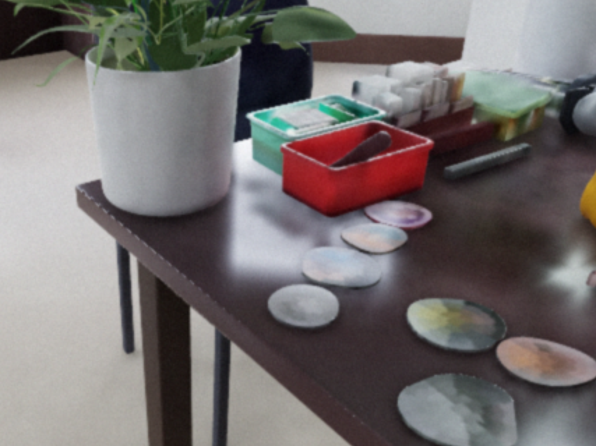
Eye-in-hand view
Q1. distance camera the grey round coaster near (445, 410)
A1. Close to 51.5 cm.

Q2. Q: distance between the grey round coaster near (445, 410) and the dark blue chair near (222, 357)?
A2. Just about 74.5 cm.

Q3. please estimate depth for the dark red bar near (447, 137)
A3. Around 93.9 cm.

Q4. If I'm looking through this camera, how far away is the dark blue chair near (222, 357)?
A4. Somewhere near 121.4 cm.

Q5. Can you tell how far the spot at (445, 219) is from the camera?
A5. About 78.5 cm from the camera.

